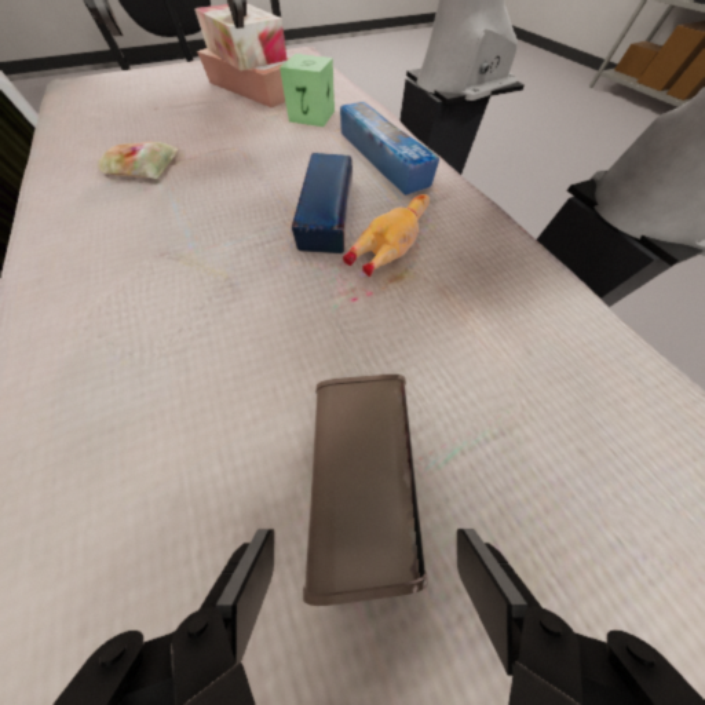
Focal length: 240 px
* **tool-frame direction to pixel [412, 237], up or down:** up
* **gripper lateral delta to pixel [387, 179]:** right: 2 inches
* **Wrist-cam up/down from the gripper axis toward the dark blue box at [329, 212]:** up
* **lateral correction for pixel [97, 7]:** left: 7 inches
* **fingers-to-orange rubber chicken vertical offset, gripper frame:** up: 9 inches
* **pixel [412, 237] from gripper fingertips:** 11 inches
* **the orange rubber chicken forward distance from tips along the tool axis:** 5 inches
